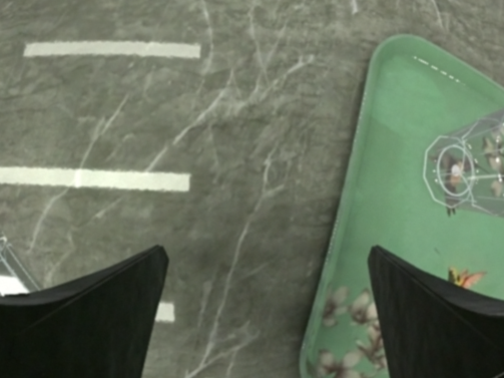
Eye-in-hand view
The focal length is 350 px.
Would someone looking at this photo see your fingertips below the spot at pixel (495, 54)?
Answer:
Yes.
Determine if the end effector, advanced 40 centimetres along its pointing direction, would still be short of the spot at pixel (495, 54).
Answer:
No.
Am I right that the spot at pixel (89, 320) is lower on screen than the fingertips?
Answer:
Yes.
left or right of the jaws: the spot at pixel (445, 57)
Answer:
Right.
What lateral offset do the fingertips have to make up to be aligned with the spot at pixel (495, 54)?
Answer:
Right by 24.4 centimetres.
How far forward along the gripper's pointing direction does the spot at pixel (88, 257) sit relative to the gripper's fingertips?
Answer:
3.4 centimetres.
